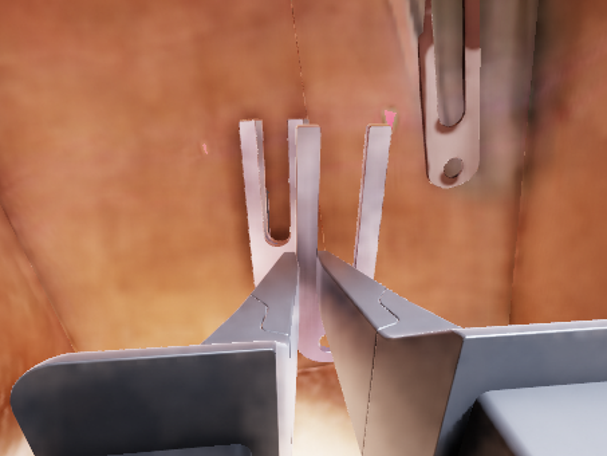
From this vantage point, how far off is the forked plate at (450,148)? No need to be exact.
Roughly 15 cm.
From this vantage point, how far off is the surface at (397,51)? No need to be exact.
Roughly 13 cm.
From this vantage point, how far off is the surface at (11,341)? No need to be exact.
Roughly 14 cm.
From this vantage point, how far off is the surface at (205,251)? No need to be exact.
Roughly 16 cm.
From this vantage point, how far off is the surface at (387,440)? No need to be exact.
Roughly 6 cm.
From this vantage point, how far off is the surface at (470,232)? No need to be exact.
Roughly 17 cm.
